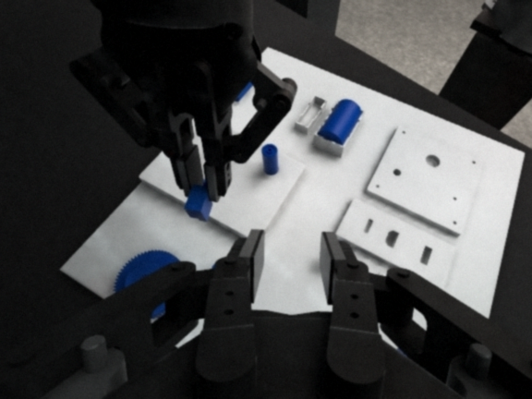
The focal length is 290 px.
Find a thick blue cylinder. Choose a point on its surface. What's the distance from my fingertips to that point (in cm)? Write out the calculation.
Where the fingertips would meet: at (292, 252), depth ≈ 15.6 cm
Thick blue cylinder: at (336, 120), depth ≈ 33.9 cm
Ahead = object depth − fingertip depth = 33.9 − 15.6 = 18.3 cm
Right of the fingertips ≈ 4.5 cm
Down from the fingertips ≈ -11.9 cm
Total distance = √(ahead² + right² + down²) = √(18.3² + 4.5² + (-11.9)²) = 22.3 cm
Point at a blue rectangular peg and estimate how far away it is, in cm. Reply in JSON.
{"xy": [200, 201], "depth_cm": 21.5}
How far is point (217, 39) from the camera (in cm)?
14.5
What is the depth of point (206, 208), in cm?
22.3
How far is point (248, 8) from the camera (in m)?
0.142
